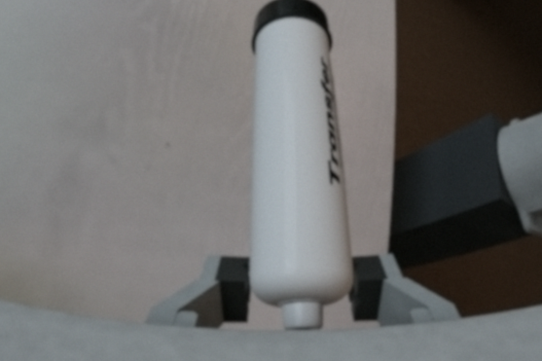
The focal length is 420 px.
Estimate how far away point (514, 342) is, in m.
0.078
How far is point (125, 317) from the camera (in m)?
0.256
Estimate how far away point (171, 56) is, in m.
0.367
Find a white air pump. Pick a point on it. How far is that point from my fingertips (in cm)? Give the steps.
Where the fingertips would meet: at (299, 270), depth ≈ 14.2 cm
White air pump: at (287, 49), depth ≈ 17.1 cm
Ahead = object depth - fingertip depth = 17.1 - 14.2 = 2.9 cm
Right of the fingertips ≈ -0.4 cm
Down from the fingertips ≈ -8.4 cm
Total distance = sqrt(ahead^2 + right^2 + down^2) = sqrt(2.9^2 + (-0.4)^2 + (-8.4)^2) = 8.9 cm
